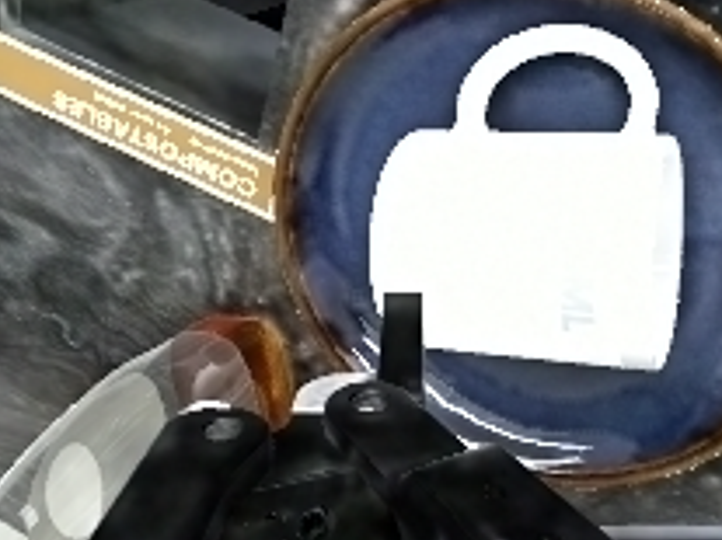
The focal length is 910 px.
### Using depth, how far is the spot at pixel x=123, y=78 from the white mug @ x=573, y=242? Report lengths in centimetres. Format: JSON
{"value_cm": 27.0}

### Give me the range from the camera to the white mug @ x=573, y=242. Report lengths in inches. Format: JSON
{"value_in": 11.0}

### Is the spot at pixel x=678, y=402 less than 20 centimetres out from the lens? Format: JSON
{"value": false}

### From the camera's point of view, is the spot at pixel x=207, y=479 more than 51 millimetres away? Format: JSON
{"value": true}

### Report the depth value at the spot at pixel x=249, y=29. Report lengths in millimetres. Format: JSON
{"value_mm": 559}

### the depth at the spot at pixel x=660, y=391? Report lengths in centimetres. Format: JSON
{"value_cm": 37.3}

